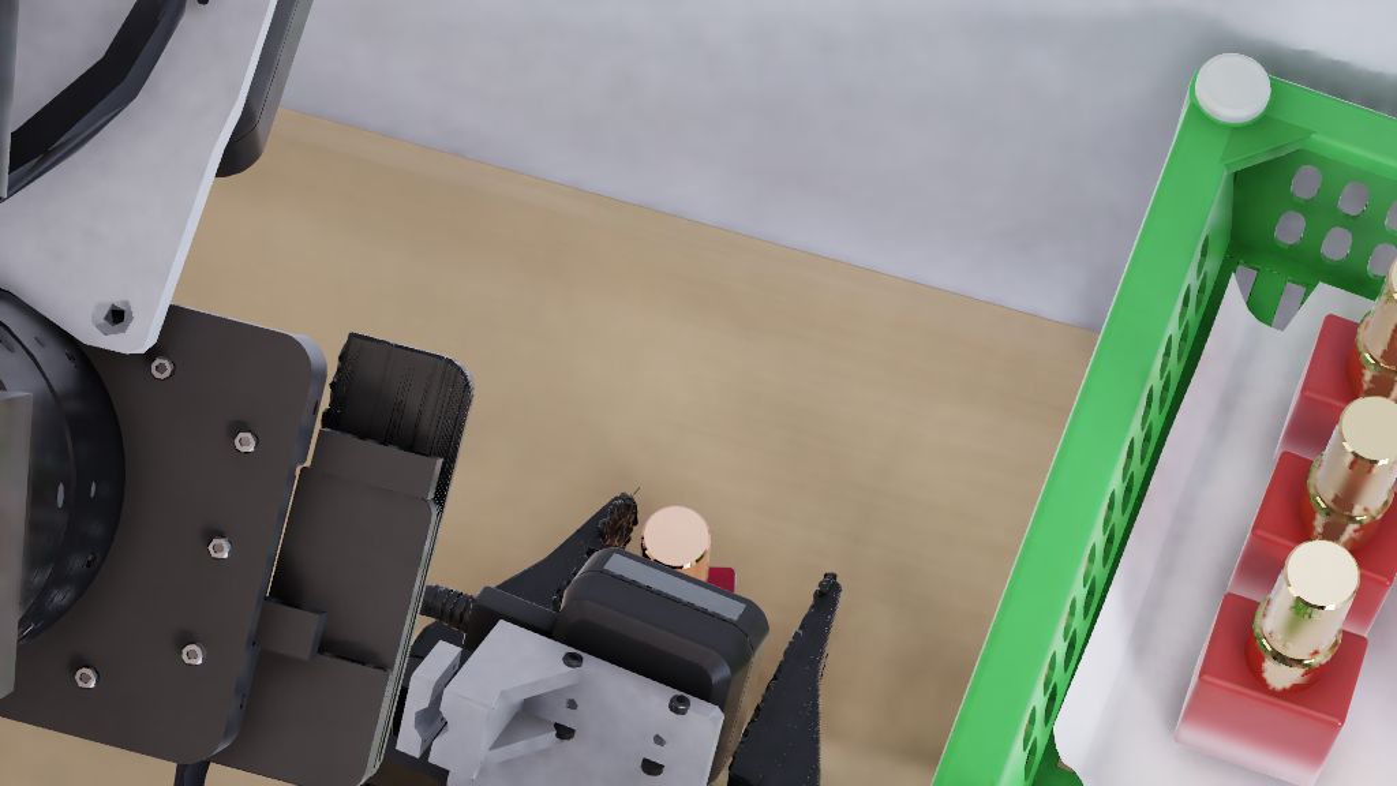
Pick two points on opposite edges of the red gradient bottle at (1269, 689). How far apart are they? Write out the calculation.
Real span ≈ 3.2 cm
Edges: (1196, 665), (1346, 715)
Span in pixels = √((1346 − 1196)² + (715 − 665)²) = 158 px
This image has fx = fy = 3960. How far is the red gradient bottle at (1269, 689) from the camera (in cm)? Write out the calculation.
Depth = focal length × real span ÷ span in pixels = 3960 × 3.2 ÷ 158 = 80.2 cm
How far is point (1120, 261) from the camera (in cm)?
99.6
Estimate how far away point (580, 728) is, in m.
0.820
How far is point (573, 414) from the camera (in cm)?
101.6
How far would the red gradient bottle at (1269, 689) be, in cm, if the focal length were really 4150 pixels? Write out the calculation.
Depth = focal length × real span ÷ span in pixels = 4150 × 3.2 ÷ 158 = 84.1 cm
